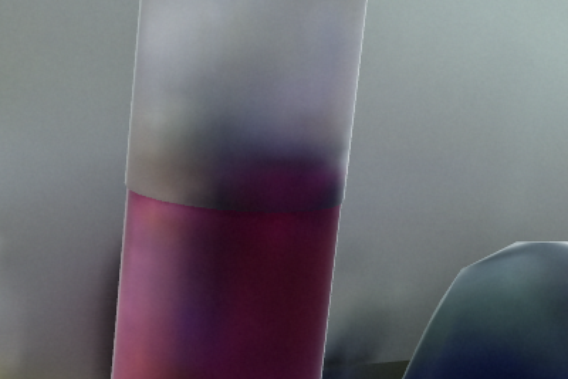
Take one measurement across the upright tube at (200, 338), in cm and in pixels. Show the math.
Real span ≈ 4.6 cm
Edges: (115, 331), (325, 349)
Apparent span = √((325 − 115)² + (349 − 331)²) = 211 px
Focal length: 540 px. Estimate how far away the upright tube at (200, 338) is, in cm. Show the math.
Depth = focal length × real span / apparent span = 540 × 4.6 / 211 = 11.8 cm
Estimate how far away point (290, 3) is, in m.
0.105
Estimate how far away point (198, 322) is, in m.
0.108
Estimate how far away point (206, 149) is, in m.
0.105
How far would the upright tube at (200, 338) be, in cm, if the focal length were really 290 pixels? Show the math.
Depth = focal length × real span / apparent span = 290 × 4.6 / 211 = 6.3 cm
